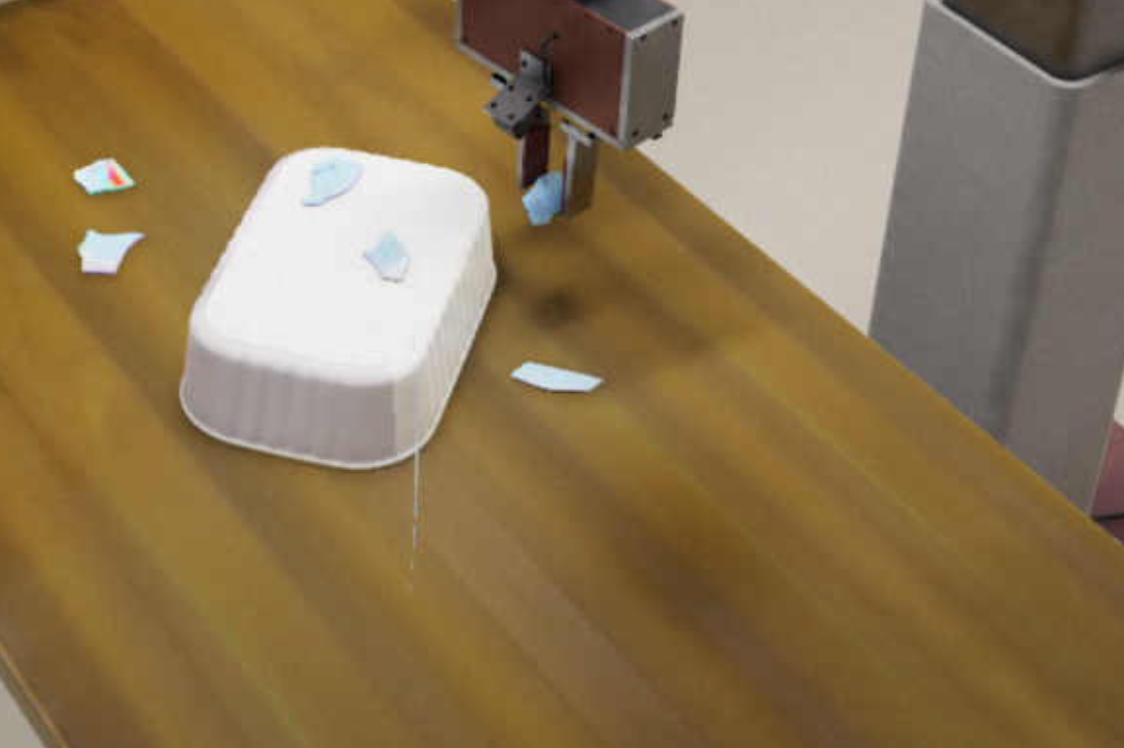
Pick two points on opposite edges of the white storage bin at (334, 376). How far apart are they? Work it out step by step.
True size ~ 16.8 cm
Opposite edges: (220, 258), (465, 356)
Size in pixels = sqrt((465 - 220)**2 + (356 - 258)**2) = 264 px
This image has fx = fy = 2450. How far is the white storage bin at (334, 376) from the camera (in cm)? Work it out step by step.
Depth = focal length * true size / size in pixels = 2450 * 16.8 / 264 = 155.9 cm
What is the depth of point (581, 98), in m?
1.488
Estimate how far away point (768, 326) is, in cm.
159.8
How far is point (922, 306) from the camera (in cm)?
177.5
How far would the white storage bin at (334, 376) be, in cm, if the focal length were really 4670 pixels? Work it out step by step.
Depth = focal length * true size / size in pixels = 4670 * 16.8 / 264 = 297.2 cm
